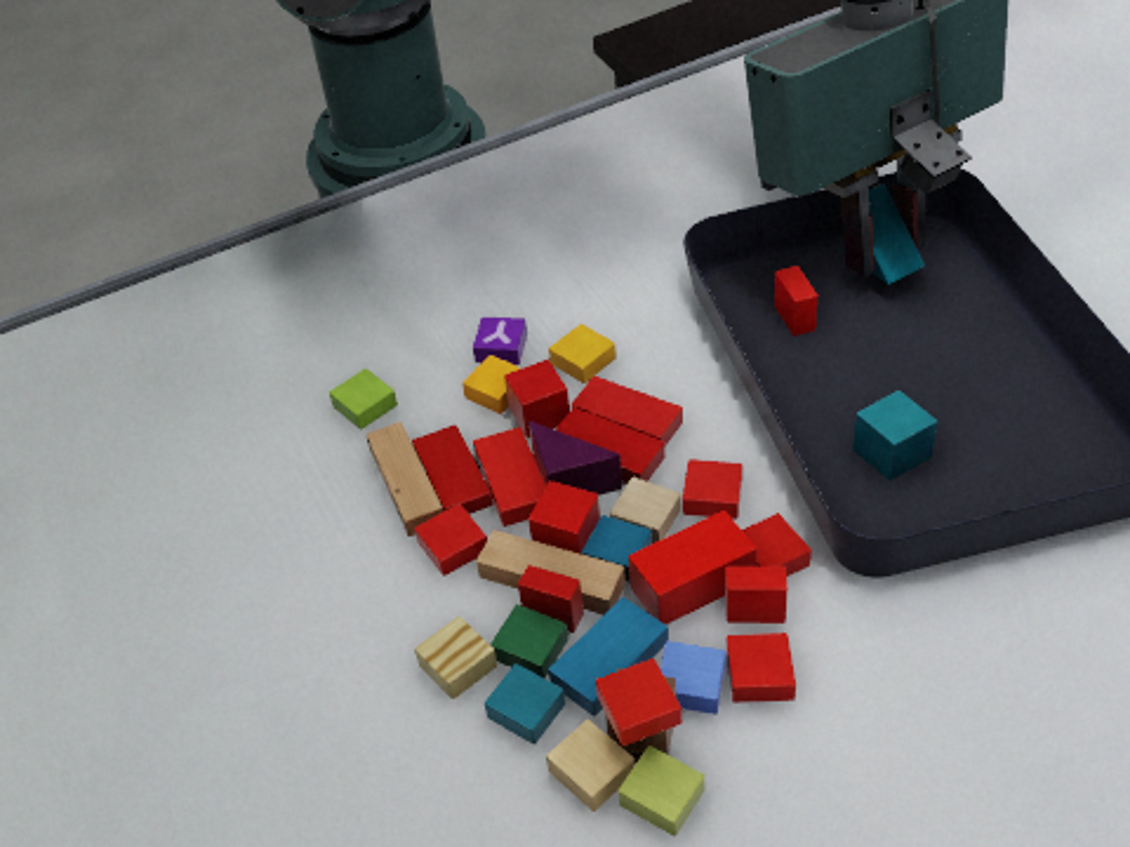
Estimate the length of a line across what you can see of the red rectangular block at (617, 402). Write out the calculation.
True size ≈ 6.1 cm
Opposite edges: (583, 388), (677, 428)
Apparent size = √((677 - 583)² + (428 - 388)²) = 102 px
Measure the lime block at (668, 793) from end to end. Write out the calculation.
True size ≈ 3.2 cm
Opposite edges: (630, 772), (694, 808)
Apparent size = √((694 - 630)² + (808 - 772)²) = 73 px
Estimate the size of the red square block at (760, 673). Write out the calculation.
True size ≈ 3.2 cm
Opposite edges: (758, 635), (762, 700)
Apparent size = √((762 - 758)² + (700 - 635)²) = 65 px
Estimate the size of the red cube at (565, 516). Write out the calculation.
True size ≈ 3.4 cm
Opposite edges: (534, 508), (595, 525)
Apparent size = √((595 - 534)² + (525 - 508)²) = 63 px
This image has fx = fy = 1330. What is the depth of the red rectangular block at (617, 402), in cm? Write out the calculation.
Distance from the camera = focal length · true size / apparent size = 1330 · 6.1 / 102 = 79.5 cm
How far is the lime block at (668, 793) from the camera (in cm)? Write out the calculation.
Distance from the camera = focal length · true size / apparent size = 1330 · 3.2 / 73 = 58.3 cm
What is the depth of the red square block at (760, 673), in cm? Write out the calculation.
Distance from the camera = focal length · true size / apparent size = 1330 · 3.2 / 65 = 65.5 cm
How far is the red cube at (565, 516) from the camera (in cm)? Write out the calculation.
Distance from the camera = focal length · true size / apparent size = 1330 · 3.4 / 63 = 71.8 cm
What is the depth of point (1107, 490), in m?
0.650
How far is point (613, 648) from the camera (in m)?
0.658
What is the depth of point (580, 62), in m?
2.456
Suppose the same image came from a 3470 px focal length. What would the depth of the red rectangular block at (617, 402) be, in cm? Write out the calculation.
Distance from the camera = focal length · true size / apparent size = 3470 · 6.1 / 102 = 207.5 cm
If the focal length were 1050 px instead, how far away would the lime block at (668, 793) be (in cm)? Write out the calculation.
Distance from the camera = focal length · true size / apparent size = 1050 · 3.2 / 73 = 46.0 cm
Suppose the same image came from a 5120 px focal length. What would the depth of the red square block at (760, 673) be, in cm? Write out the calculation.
Distance from the camera = focal length · true size / apparent size = 5120 · 3.2 / 65 = 252.1 cm
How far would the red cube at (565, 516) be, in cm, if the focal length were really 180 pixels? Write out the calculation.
Distance from the camera = focal length · true size / apparent size = 180 · 3.4 / 63 = 9.7 cm
